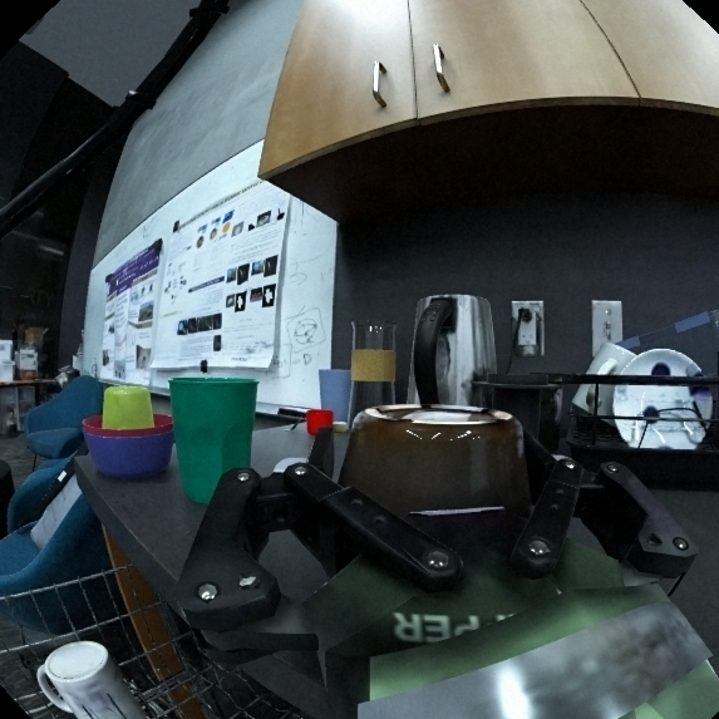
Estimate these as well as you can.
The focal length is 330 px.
Operator: Is the cabinet at (350, 14) nearer the camera than the green cup at (208, 420), or is it the reverse?
Robot: The green cup.
Operator: Estimate, in the real 3D scene, the distance from the cabinet at (350, 14) to the green cup at (208, 420). Answer in cm.
Robot: 92.5 centimeters.
Operator: quick check: the surface at (597, 112) or the surface at (385, 242) closer to cam?
Robot: The surface at (597, 112).
Operator: Assess if the dishwasher rack at (187, 649) is at a larger distance from the camera than the surface at (713, 286).
Robot: No.
Operator: camera distance: the surface at (280, 369) less than the surface at (447, 104)?
Robot: No.
Operator: Which is farther out, the surface at (562, 80) or the surface at (279, 197)?
Robot: The surface at (279, 197).
Operator: Give me the direct distance from the dishwasher rack at (187, 649) to the surface at (713, 286). Answer in cm.
Robot: 108.6 centimeters.
